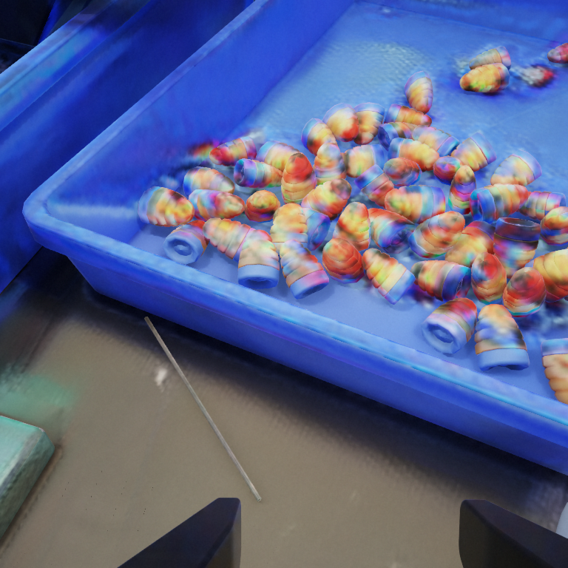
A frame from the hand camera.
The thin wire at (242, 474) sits 11.1 inches from the camera.
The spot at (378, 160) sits 16.5 inches from the camera.
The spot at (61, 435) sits 11.8 inches from the camera.
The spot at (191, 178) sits 16.0 inches from the camera.
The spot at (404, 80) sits 20.8 inches from the camera.
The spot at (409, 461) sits 11.4 inches from the camera.
